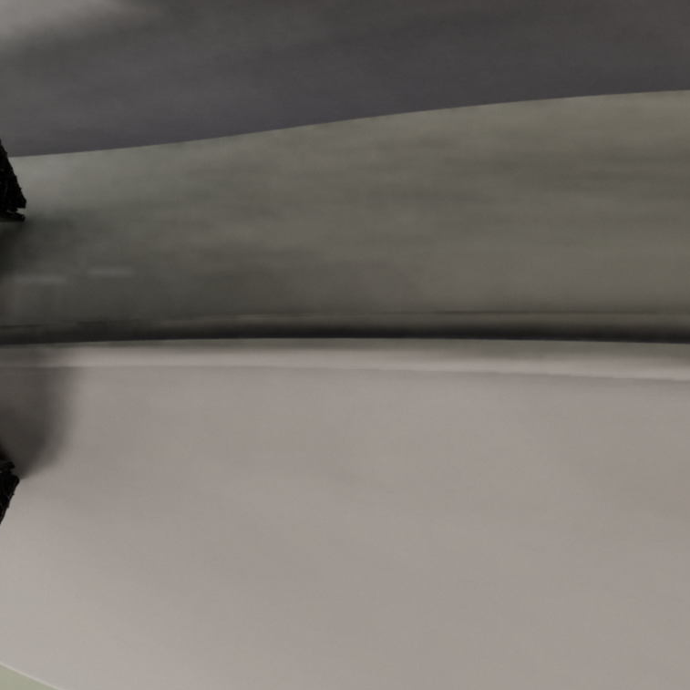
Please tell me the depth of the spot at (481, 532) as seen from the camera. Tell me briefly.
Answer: About 129 mm from the camera.
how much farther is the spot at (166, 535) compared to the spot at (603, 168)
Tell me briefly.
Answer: Roughly 48 mm.
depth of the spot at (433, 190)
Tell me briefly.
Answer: 134 mm from the camera.
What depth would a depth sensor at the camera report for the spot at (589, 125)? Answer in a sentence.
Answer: I'd say 140 mm.
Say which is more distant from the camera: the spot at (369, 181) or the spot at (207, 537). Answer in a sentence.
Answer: The spot at (207, 537) is farther.
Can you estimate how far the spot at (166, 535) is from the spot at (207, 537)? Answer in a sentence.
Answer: I'd say 12 mm.
